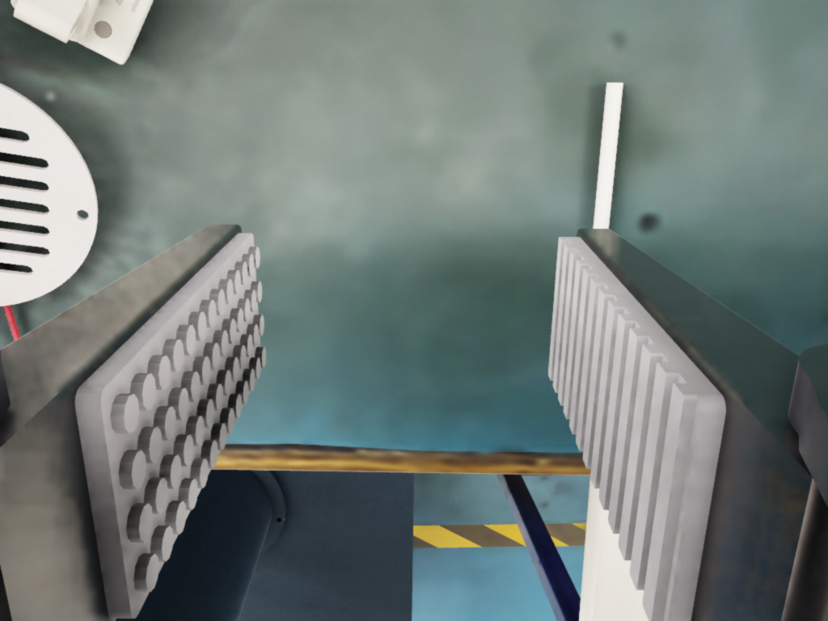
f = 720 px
1. Does the white rod seen at x=603, y=209 lie on the left-hand or right-hand side of the gripper?
right
2. Does the white fixture seen at x=61, y=243 lie on the left-hand or right-hand side of the gripper?
left
3. Does the spot at x=109, y=102 lie on the left-hand or right-hand side of the gripper?
left
4. Does the spot at x=631, y=75 lie on the left-hand or right-hand side of the gripper?
right
5. Does the spot at x=285, y=99 lie on the left-hand or right-hand side of the gripper?
left
6. Estimate how much forward motion is left before the fingertips draw even with the white rod seen at x=603, y=209. Give it in inches.
That'd be 5.6 inches.
7. Find the gripper-frame vertical offset from the pointing axis to the spot at x=631, y=75. Give it in inches.
Moving 1.2 inches up aligns it.
8. How big a vertical shift, in the tool frame, aims the gripper at the spot at x=109, y=102, in inches?
About 0.8 inches up.
